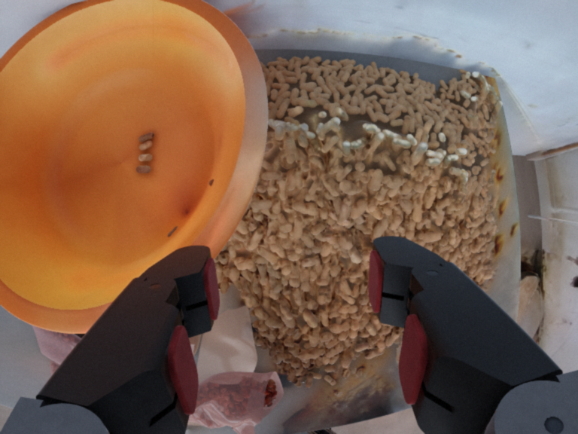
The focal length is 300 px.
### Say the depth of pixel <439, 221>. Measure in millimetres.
The depth is 454 millimetres.

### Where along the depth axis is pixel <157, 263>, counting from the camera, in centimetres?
Its depth is about 16.5 centimetres.

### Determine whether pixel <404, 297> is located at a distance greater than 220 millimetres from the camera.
No

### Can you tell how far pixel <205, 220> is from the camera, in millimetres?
Looks like 332 millimetres.

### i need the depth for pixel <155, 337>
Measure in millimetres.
The depth is 92 millimetres.

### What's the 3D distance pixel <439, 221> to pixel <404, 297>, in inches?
14.2 inches or so.

